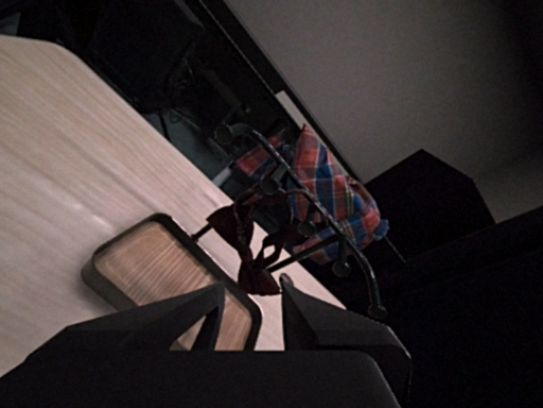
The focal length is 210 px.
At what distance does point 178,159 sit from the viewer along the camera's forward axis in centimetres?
37.5

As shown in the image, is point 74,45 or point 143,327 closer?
point 143,327

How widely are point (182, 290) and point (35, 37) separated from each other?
136.7cm

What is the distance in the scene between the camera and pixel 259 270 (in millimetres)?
225

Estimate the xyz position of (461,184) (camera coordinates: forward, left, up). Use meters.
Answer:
(1.174, -1.087, 0.112)

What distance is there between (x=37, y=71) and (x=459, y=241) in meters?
1.586

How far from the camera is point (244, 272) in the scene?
0.235 meters

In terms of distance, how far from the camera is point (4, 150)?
0.197 m

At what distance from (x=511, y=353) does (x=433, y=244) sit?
27.15 inches

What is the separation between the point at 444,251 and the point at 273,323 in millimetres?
1221

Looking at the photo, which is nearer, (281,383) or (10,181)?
(281,383)

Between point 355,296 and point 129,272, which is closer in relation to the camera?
point 129,272

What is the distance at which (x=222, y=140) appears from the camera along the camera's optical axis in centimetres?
14.3

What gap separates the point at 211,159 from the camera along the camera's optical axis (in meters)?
1.683

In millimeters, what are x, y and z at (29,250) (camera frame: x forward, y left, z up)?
(174, 205, -39)

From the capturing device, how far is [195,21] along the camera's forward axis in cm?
115.9

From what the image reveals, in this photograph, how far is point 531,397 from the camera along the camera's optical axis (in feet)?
2.309
